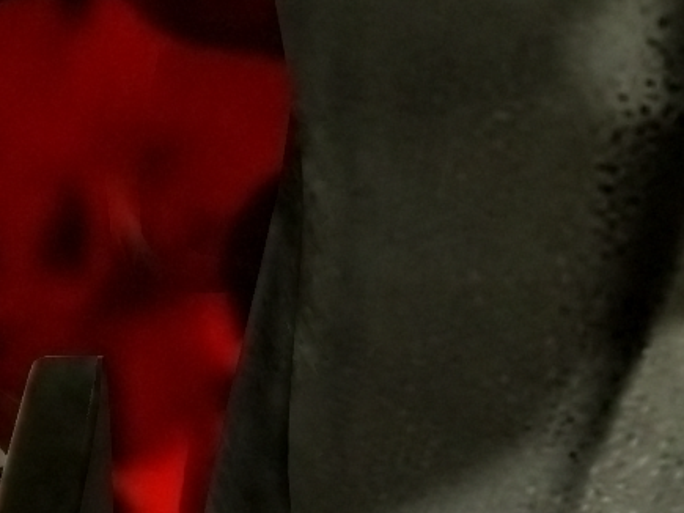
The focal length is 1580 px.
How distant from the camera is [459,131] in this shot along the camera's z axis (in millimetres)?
219

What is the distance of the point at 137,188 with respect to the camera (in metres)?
0.311

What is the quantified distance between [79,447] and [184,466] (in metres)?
0.188

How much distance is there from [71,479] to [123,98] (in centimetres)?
17.0

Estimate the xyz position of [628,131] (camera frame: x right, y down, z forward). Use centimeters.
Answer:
(3.9, -1.7, 22.0)

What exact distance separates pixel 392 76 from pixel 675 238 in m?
0.048

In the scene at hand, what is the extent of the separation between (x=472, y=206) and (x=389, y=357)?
0.026m

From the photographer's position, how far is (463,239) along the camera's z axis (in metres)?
0.226

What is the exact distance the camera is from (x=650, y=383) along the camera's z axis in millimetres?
240

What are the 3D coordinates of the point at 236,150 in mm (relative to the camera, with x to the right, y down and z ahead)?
(-21, -21, 319)

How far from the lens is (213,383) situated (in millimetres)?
310

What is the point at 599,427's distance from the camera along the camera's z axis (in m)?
0.242

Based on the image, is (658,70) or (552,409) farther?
(552,409)

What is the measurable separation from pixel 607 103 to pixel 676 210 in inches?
0.77

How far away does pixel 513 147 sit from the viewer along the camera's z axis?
22.1 centimetres

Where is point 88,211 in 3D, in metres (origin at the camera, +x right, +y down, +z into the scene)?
(-0.046, -0.008, 0.287)

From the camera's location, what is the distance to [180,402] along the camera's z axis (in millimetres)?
310

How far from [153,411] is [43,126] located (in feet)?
0.205

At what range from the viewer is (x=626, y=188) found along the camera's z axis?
224 mm
